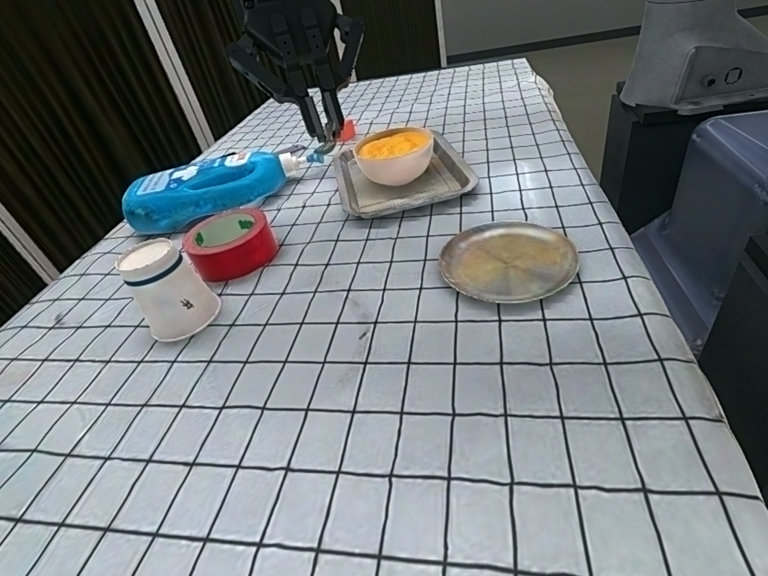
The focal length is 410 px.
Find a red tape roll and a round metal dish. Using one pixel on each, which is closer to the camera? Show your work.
Red tape roll: pixel (228, 231), depth ≈ 53.1 cm
Round metal dish: pixel (525, 255), depth ≈ 42.5 cm
Compare the depths: 42.5 < 53.1
Closer: round metal dish
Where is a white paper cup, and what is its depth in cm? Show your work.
Location: (166, 313)
Opposite edges: (146, 241), (194, 333)
Span in the image = sqrt((194 - 146)^2 + (333 - 241)^2) = 104 px
Physical span ≈ 10.4 cm
Depth = focal length * physical span / span in the image = 410 * 10.4 / 104 = 41.0 cm
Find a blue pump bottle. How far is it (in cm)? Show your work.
Location: (193, 187)
Opposite edges: (123, 213), (324, 158)
Span in the image = sqrt((324 - 123)^2 + (213 - 158)^2) = 208 px
Physical span ≈ 29.7 cm
Depth = focal length * physical span / span in the image = 410 * 29.7 / 208 = 58.5 cm
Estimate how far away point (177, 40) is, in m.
1.021
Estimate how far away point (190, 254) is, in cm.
46.2
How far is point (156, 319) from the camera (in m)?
0.400
